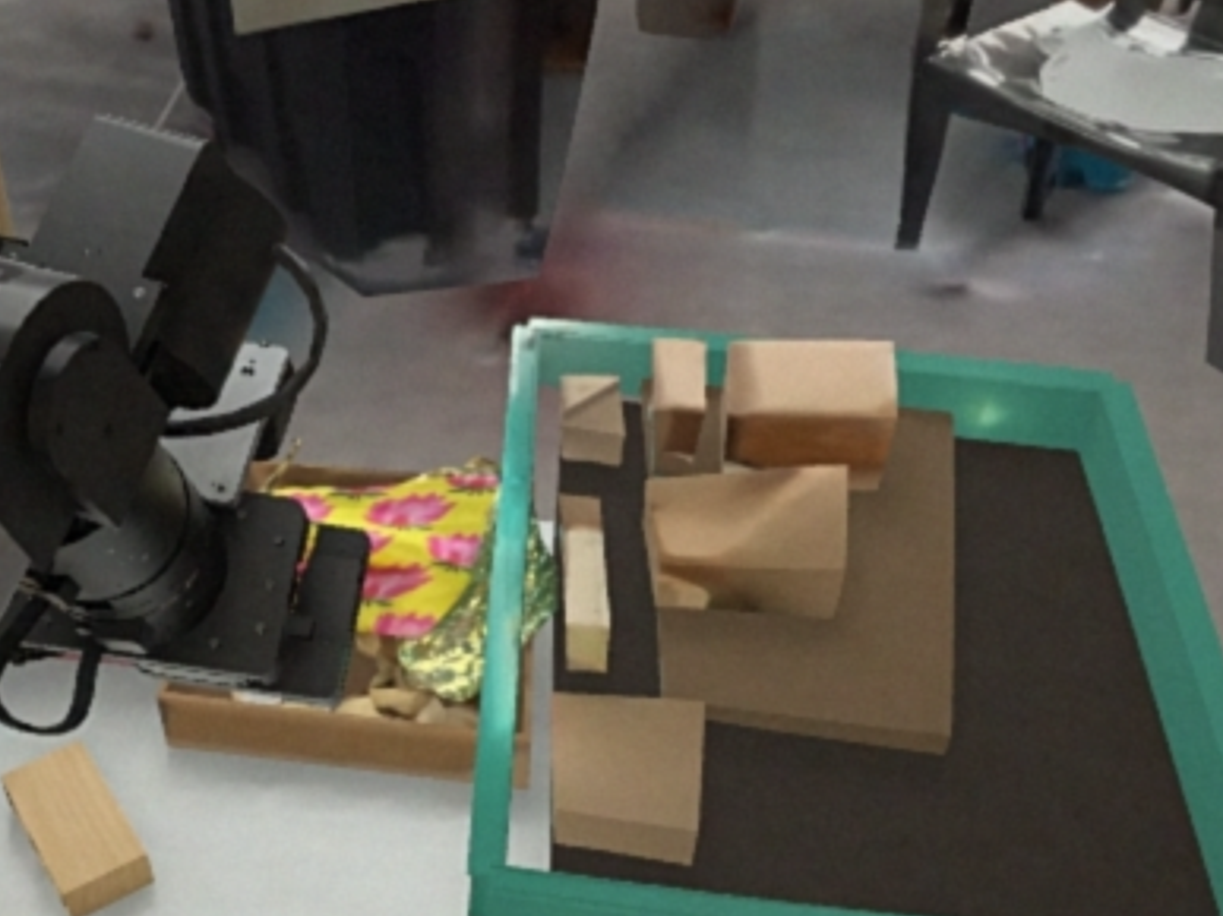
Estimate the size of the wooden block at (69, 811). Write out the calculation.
Physical size ≈ 10.0 cm
Edge pixels: (43, 758), (115, 902)
Apparent size = sqrt((115 - 43)^2 + (902 - 758)^2) = 161 px
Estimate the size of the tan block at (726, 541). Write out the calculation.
Physical size ≈ 10.7 cm
Edge pixels: (644, 541), (846, 541)
Apparent size = 846 - 644 = 202 px
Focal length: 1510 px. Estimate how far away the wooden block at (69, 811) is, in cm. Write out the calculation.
Depth = focal length * physical size / apparent size = 1510 * 10.0 / 161 = 93.8 cm
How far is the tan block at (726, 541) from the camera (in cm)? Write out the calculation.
Depth = focal length * physical size / apparent size = 1510 * 10.7 / 202 = 80.0 cm
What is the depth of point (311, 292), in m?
0.462
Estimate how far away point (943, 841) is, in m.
0.752
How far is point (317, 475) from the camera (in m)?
1.068
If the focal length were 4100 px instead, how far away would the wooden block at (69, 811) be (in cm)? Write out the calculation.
Depth = focal length * physical size / apparent size = 4100 * 10.0 / 161 = 254.7 cm
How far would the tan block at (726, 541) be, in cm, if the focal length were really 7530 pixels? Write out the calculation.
Depth = focal length * physical size / apparent size = 7530 * 10.7 / 202 = 398.9 cm
